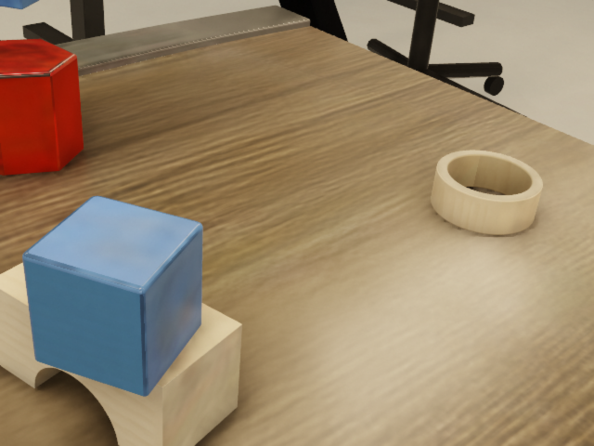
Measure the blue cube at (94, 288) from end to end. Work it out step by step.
True size ≈ 4.4 cm
Endpoints: (24, 270), (201, 317)
Apparent size = √((201 − 24)² + (317 − 270)²) = 183 px
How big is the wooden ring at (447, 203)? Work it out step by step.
True size ≈ 4.0 cm
Endpoints: (433, 182), (538, 203)
Apparent size = √((538 − 433)² + (203 − 182)²) = 107 px
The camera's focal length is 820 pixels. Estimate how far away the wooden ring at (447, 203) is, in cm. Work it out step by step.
Depth = focal length × true size ÷ apparent size = 820 × 4.0 ÷ 107 = 30.7 cm
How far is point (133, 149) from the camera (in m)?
0.34
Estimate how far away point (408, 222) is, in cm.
31.0
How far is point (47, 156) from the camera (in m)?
0.32
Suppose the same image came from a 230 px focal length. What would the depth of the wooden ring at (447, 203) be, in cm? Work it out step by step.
Depth = focal length × true size ÷ apparent size = 230 × 4.0 ÷ 107 = 8.6 cm
